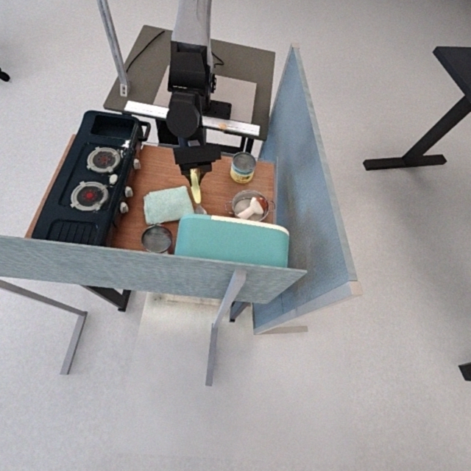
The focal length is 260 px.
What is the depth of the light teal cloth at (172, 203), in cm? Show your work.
Physical size ≈ 12.0 cm
Opposite edges: (144, 210), (190, 200)
Size in the image = √((190 − 144)² + (210 − 200)²) = 47 px
Depth = focal length × physical size / size in the image = 260 × 12.0 / 47 = 66.4 cm
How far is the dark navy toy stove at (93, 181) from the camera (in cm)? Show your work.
Physical size ≈ 17.9 cm
Opposite edges: (60, 168), (128, 196)
Size in the image = √((128 − 60)² + (196 − 168)²) = 74 px
Depth = focal length × physical size / size in the image = 260 × 17.9 / 74 = 62.9 cm
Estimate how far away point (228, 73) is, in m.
0.957
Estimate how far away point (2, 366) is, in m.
1.090
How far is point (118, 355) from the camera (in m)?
1.158
